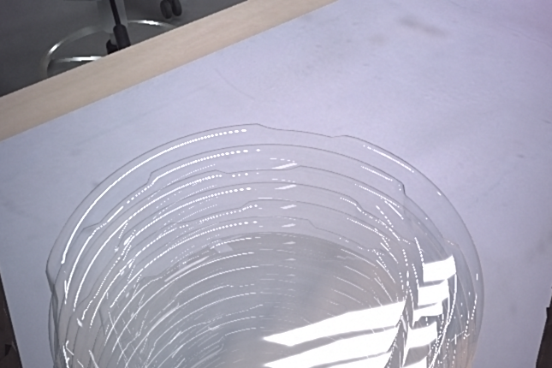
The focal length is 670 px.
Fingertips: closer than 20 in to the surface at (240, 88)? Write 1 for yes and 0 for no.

1

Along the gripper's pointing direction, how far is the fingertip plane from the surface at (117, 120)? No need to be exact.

29 cm along the approach axis.

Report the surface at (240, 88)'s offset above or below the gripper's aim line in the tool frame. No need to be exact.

The gripper's vertical error to the surface at (240, 88), expressed in its own frame, is 7 cm down.

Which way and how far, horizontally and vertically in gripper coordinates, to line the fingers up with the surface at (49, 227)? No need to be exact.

You'd move 12 cm to the left and 10 cm down.

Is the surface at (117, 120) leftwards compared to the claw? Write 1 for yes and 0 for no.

1

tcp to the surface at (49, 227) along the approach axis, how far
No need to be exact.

That'd be 20 cm.

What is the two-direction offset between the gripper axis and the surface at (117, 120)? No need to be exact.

In the gripper's frame, pointing the fingers straight at the surface at (117, 120) calls for a shift of 10 cm to the left and 8 cm down.

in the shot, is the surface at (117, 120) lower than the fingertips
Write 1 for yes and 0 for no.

0.

